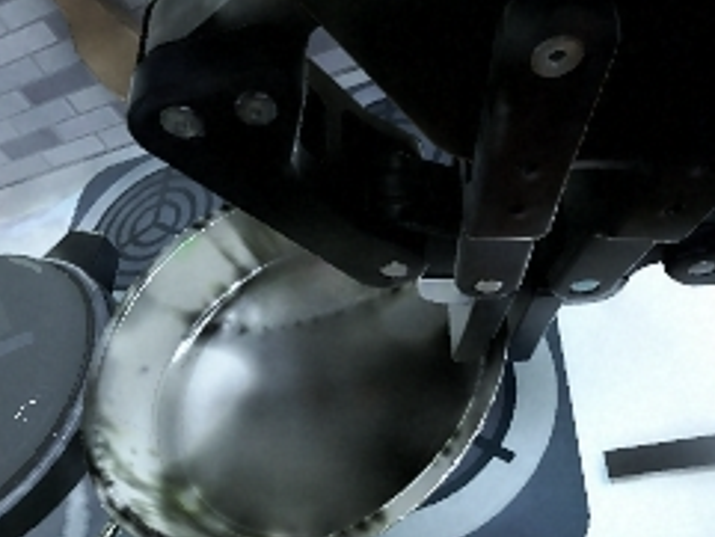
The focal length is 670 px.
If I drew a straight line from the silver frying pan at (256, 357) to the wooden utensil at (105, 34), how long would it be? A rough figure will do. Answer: 9 inches
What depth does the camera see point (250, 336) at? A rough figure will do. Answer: 8 inches
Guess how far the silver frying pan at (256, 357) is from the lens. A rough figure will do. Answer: 8 inches
